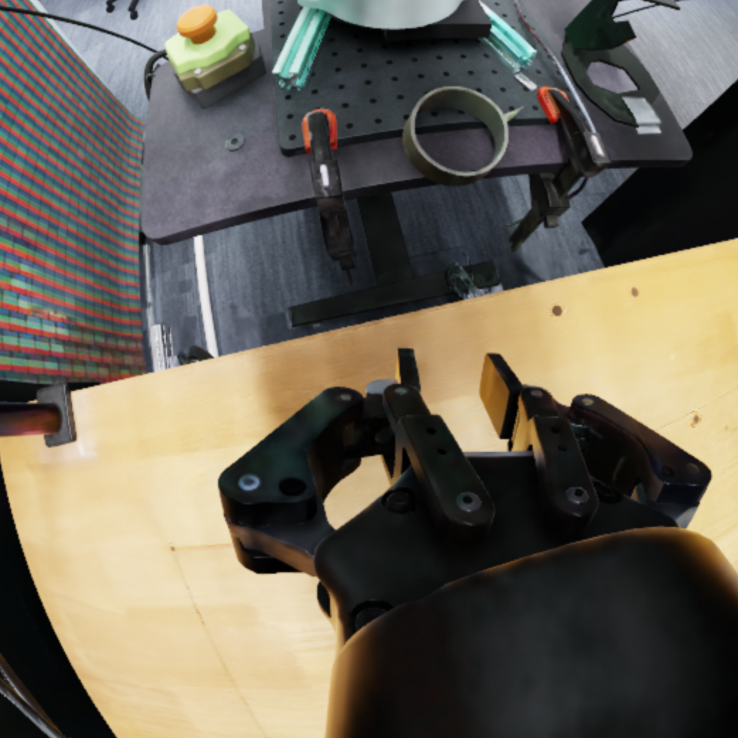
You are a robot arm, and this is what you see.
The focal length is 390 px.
**Can you tell how far the open ring at (419, 160) is from the camera?
1) 0.28m
2) 0.60m
3) 2.69m
4) 1.27m**
1

**What depth would a depth sensor at the camera report for the stop button at (214, 70)?
1) 0.27m
2) 0.06m
3) 0.13m
4) 0.54m**
1

**Is distance camera to the surface at (320, 356) smaller than 0.1m?
1) Yes
2) No**
2

**Would you say the surface at (302, 53) or the surface at (478, 238) is farther from the camera?
1) the surface at (478, 238)
2) the surface at (302, 53)**
1

